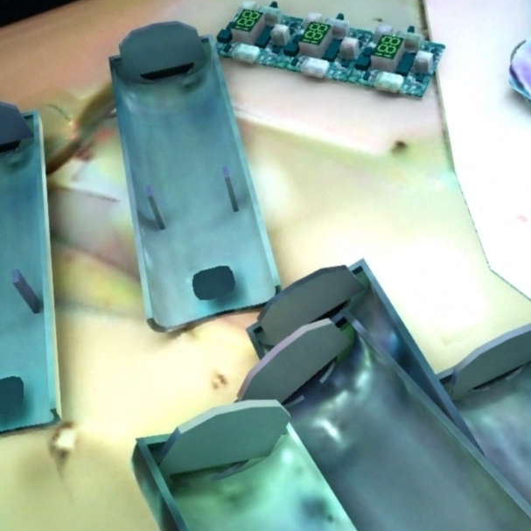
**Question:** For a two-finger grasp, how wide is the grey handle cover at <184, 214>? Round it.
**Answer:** approx. 0.03 metres

